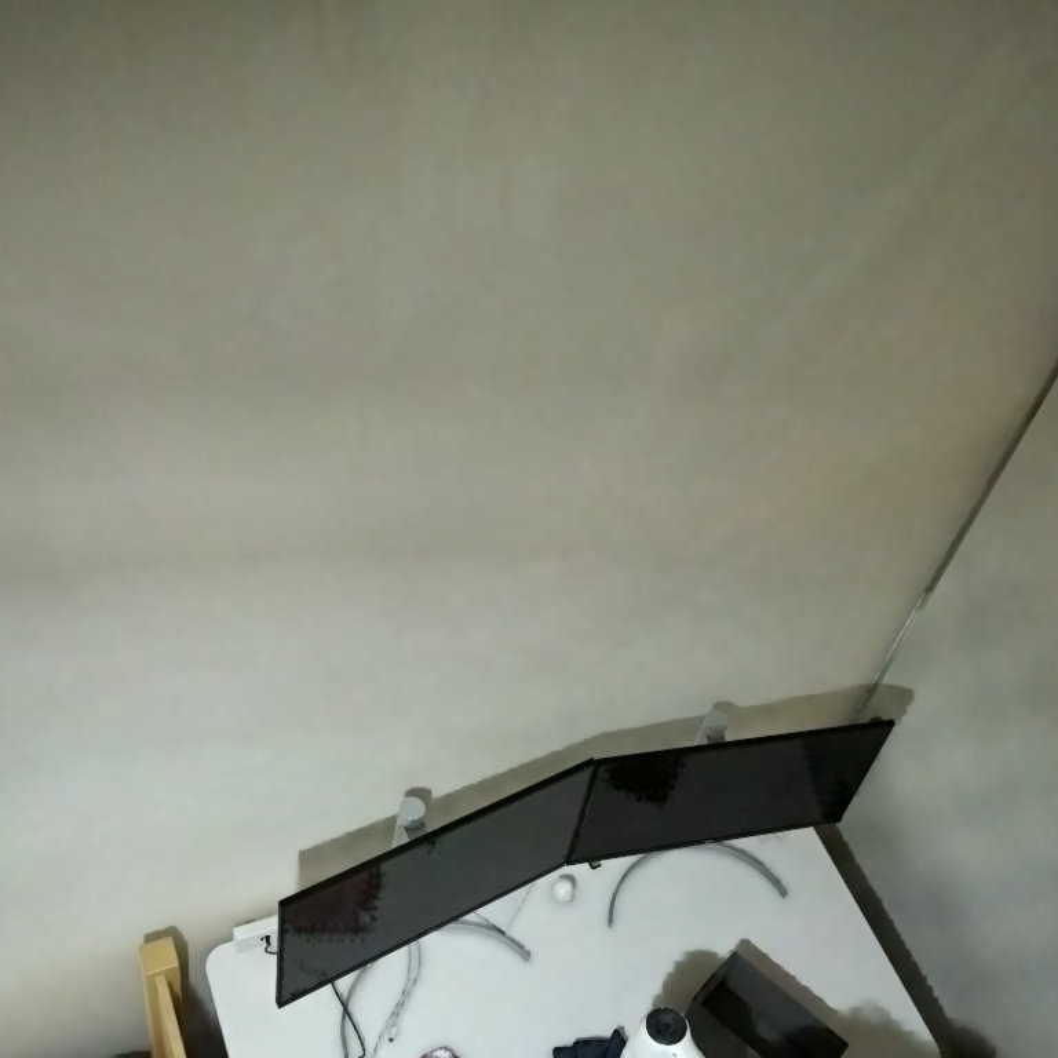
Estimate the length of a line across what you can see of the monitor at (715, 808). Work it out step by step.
Actual size ≈ 61.1 cm
Edge pixels: (574, 832), (859, 785)
Size in the image = √((859 - 574)² + (832 - 785)²) = 289 px
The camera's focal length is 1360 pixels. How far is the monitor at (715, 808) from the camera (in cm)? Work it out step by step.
Distance from the camera = focal length × actual size / size in the image = 1360 × 61.1 / 289 = 287.5 cm
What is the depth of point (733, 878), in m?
2.991
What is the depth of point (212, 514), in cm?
177.2
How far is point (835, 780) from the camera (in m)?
2.764
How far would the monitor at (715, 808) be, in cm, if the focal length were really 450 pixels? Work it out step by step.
Distance from the camera = focal length × actual size / size in the image = 450 × 61.1 / 289 = 95.1 cm
